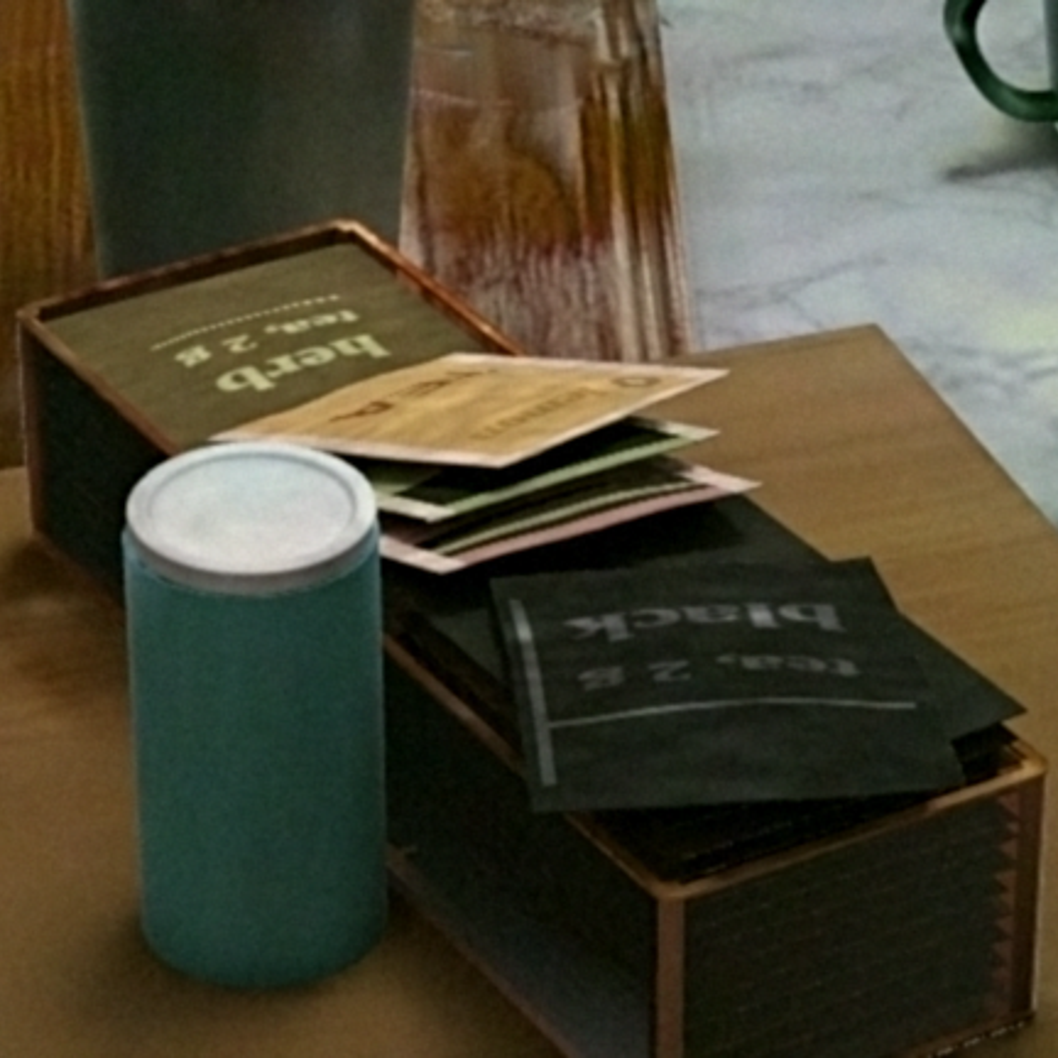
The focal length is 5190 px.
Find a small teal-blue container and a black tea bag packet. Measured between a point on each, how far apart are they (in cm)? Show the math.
Small teal-blue container: at (268, 686), depth ≈ 88.6 cm
Black tea bag packet: at (618, 696), depth ≈ 86.9 cm
Difference across the image ≈ 5.9 cm
Depth difference = 88.6 - 86.9 = 1.7 cm
Straight-line distance = sqrt(difference across the image^2 + depth difference^2) = sqrt(5.9^2 + 1.7^2) = 6.1 cm
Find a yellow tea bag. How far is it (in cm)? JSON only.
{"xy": [515, 402], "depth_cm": 95.4}
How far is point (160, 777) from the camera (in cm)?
90.4
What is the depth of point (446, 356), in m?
1.016
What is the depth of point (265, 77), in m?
1.228
